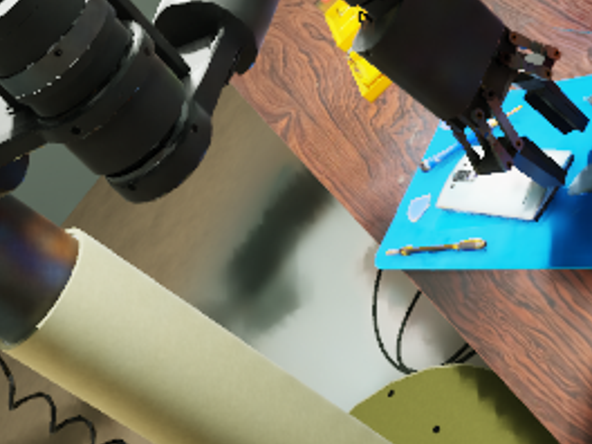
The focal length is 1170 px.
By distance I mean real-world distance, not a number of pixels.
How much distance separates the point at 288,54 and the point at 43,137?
3.464 feet

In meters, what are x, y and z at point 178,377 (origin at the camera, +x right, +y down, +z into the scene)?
(-0.128, 0.169, 1.259)

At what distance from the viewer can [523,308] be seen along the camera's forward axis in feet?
3.198

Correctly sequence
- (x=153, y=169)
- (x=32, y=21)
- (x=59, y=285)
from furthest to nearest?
1. (x=59, y=285)
2. (x=153, y=169)
3. (x=32, y=21)

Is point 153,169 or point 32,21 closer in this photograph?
point 32,21

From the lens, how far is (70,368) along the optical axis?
1.221m

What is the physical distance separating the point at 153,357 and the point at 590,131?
19.84 inches

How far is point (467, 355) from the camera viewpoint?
2.186 metres

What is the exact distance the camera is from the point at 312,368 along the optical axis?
8.360ft

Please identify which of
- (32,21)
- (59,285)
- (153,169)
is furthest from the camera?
(59,285)

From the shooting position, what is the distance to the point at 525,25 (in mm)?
1222

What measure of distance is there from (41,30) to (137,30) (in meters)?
0.062

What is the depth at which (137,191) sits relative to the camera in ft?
2.050

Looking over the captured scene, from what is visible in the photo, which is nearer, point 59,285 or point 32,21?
point 32,21

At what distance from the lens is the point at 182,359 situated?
1262mm

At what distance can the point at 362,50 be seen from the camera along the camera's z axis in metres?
0.879

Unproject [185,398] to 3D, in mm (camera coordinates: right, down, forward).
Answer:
(-121, 193, 1267)

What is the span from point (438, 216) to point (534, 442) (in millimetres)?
452

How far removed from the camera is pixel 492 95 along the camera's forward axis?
920mm

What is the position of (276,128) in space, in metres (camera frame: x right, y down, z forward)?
(-0.026, -0.121, 1.528)

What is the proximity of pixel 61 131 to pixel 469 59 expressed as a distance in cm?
41.2

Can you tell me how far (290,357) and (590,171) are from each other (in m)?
1.691
